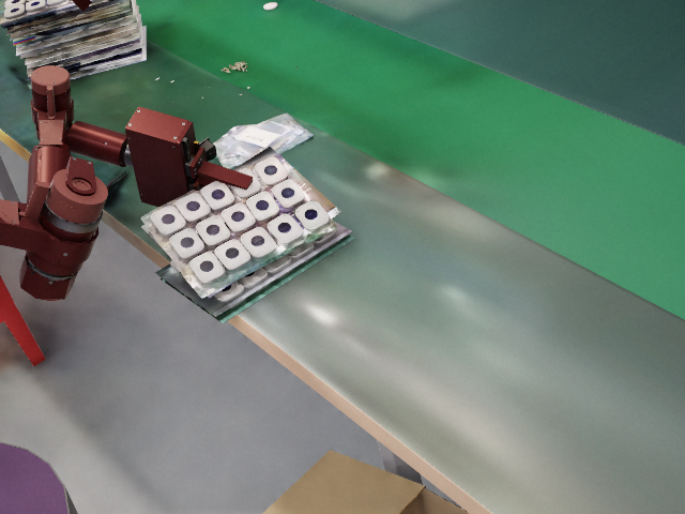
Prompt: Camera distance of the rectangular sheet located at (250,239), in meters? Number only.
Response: 1.7

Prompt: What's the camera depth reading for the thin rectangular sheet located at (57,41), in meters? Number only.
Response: 2.4

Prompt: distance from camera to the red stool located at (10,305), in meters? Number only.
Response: 3.0

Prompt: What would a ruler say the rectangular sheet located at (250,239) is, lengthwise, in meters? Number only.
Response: 0.2

